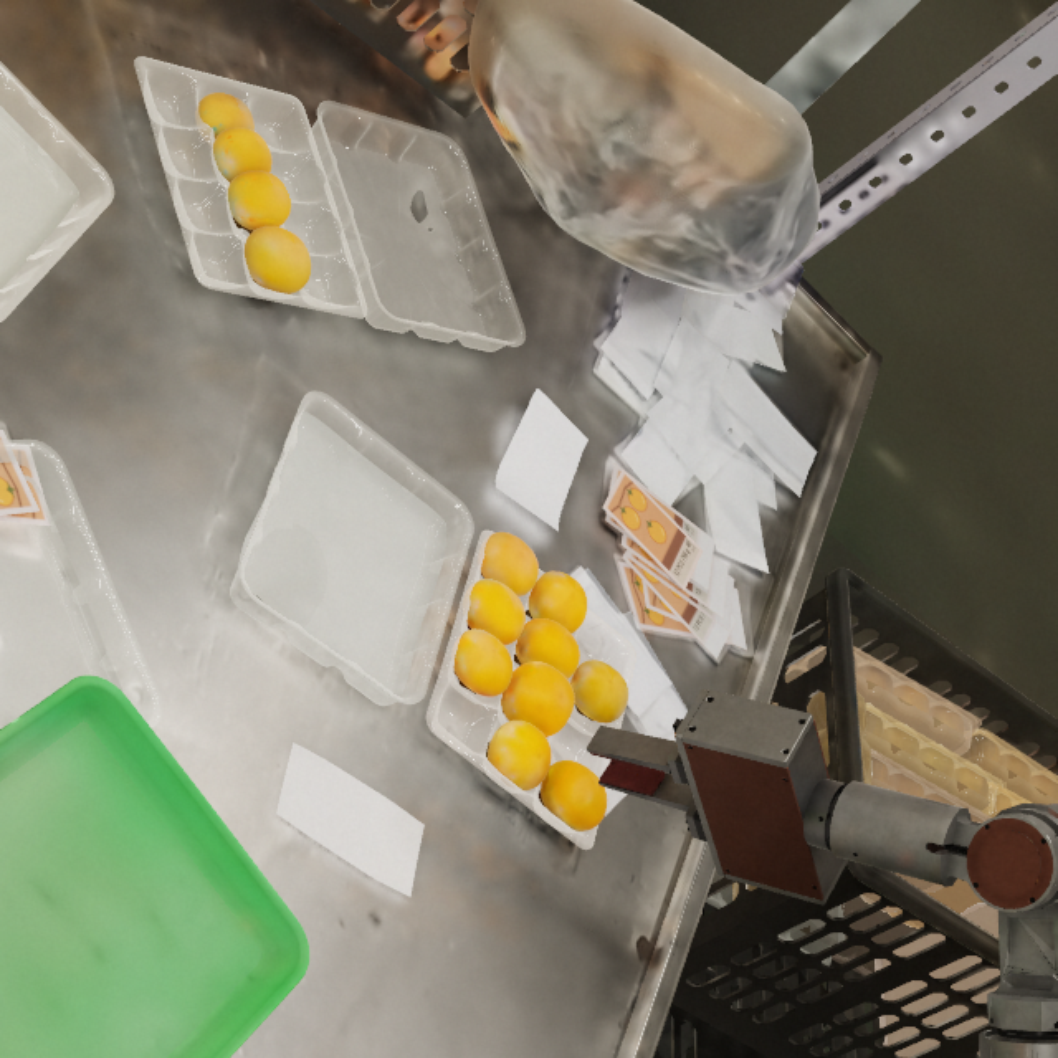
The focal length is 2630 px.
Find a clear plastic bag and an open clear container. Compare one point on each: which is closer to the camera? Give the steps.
Clear plastic bag: at (657, 161), depth ≈ 212.5 cm
Open clear container: at (319, 549), depth ≈ 188.4 cm
Comparison: 188.4 < 212.5
Closer: open clear container
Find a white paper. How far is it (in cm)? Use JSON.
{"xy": [305, 800], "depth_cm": 175.6}
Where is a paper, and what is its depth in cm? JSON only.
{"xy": [658, 460], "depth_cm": 223.3}
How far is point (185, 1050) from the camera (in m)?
1.453
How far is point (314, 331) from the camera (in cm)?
201.4
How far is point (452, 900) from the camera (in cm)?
180.9
